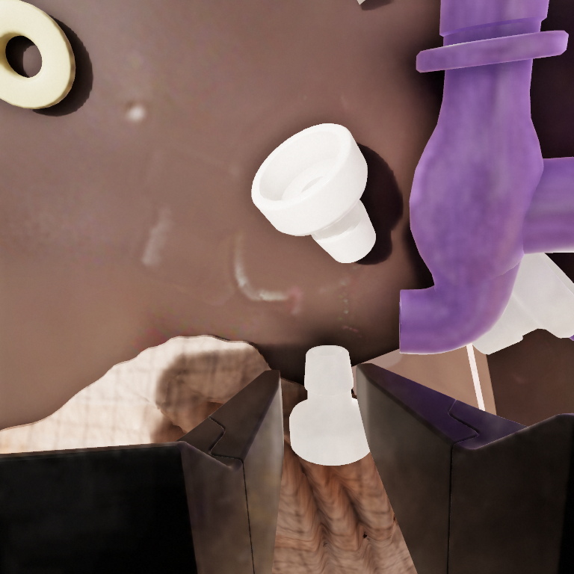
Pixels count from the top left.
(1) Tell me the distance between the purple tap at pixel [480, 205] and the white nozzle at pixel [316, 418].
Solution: Roughly 6.9 centimeters
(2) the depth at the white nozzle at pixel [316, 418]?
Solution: Roughly 11.4 centimeters
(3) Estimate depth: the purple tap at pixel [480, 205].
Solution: Roughly 8.2 centimeters
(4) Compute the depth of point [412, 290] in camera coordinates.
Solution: Roughly 11.1 centimeters
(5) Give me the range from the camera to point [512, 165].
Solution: Roughly 8.0 centimeters
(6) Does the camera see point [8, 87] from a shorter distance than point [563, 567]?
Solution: No
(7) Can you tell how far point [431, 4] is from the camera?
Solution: Roughly 9.0 centimeters
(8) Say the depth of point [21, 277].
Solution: Roughly 10.4 centimeters
